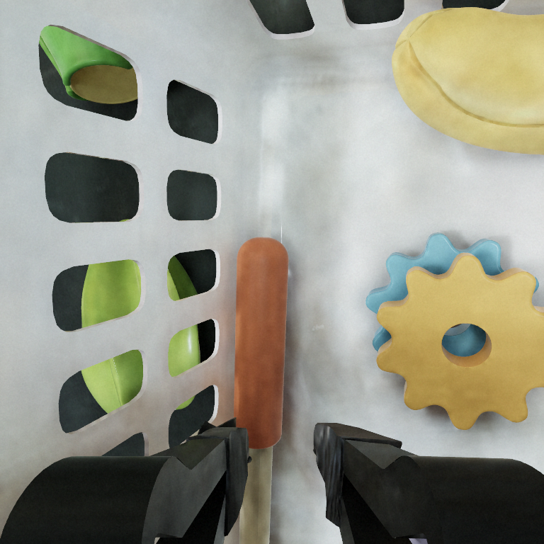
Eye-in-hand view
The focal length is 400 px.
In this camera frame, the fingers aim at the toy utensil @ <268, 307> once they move up.
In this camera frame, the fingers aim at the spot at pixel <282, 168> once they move up.
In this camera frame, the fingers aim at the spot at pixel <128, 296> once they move up.
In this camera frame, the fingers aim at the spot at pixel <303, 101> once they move up.
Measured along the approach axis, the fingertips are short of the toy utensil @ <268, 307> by 0.7 cm.
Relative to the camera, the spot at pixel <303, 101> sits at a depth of 14.4 cm.
